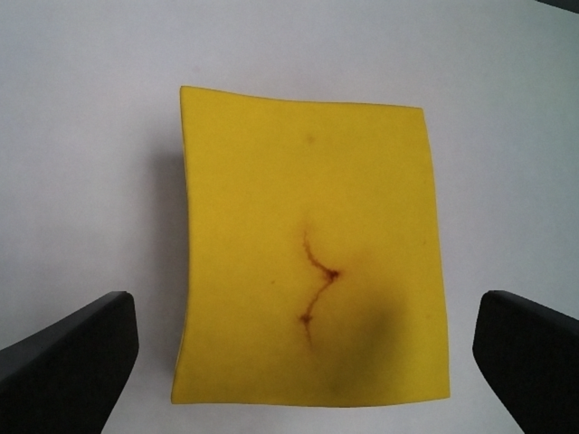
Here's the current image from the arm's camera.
<question>distance from camera to the yellow sponge at (x=293, y=311)? (Unit: millimeters)</question>
<answer>138</answer>
<question>What's the range from the camera to the surface at (x=458, y=92)? (Unit: millimeters)</question>
<answer>250</answer>
<question>In terms of distance from the camera, does the surface at (x=33, y=416) exceed the surface at (x=333, y=249)? Return a boolean.</question>
<answer>False</answer>
<question>Can you tell how far the surface at (x=529, y=217) is from the camera? (Unit: millimeters)</question>
<answer>244</answer>
